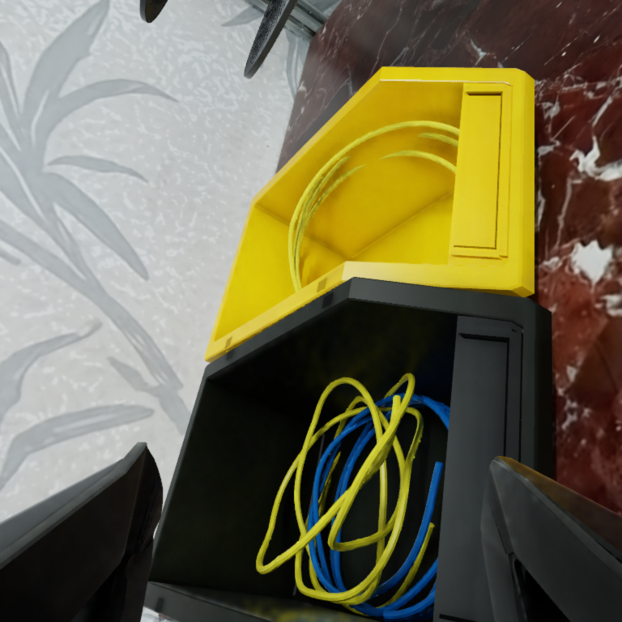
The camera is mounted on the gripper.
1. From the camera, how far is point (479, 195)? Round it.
23 centimeters
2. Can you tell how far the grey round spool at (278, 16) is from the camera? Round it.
29 centimeters
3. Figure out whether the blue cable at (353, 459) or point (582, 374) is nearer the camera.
point (582, 374)
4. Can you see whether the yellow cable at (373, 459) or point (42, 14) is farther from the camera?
point (42, 14)
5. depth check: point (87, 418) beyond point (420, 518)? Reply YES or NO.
YES
